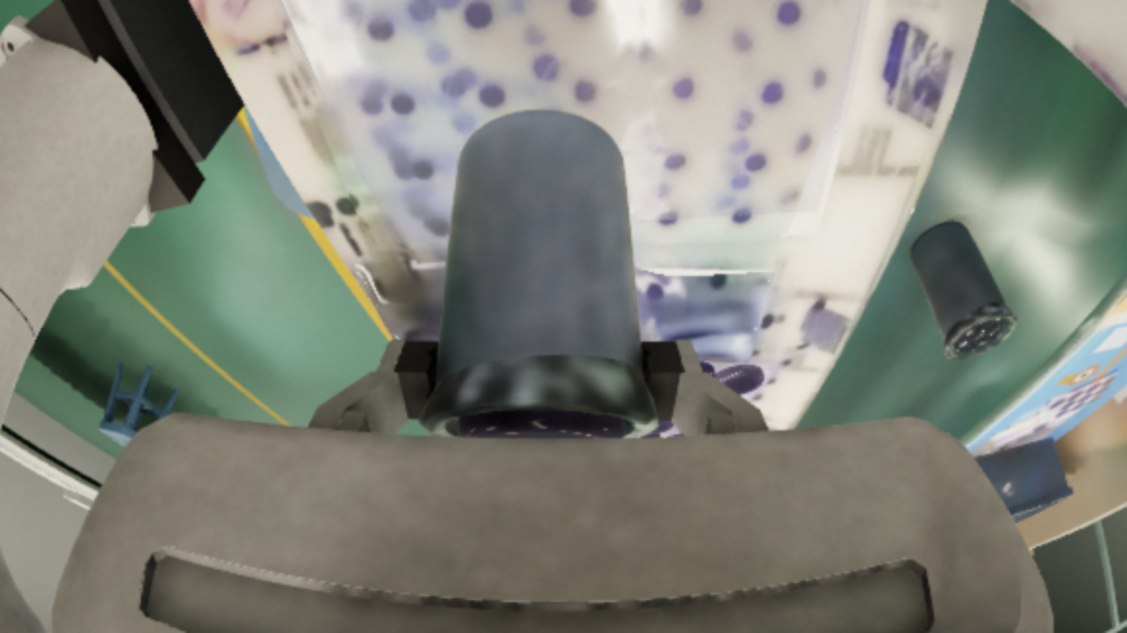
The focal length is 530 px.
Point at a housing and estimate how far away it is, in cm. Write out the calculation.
Position in the image: (545, 176)
Opposite edges: (443, 274), (634, 274)
Apparent size = 634 - 443 = 191 px
Actual size ≈ 5.5 cm
Depth = focal length · actual size / apparent size = 530 · 5.5 / 191 = 15.3 cm
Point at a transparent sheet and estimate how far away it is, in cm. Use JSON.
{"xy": [799, 224], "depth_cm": 33.2}
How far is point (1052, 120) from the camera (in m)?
0.256
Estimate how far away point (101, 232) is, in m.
0.240
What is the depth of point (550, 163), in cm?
15.1
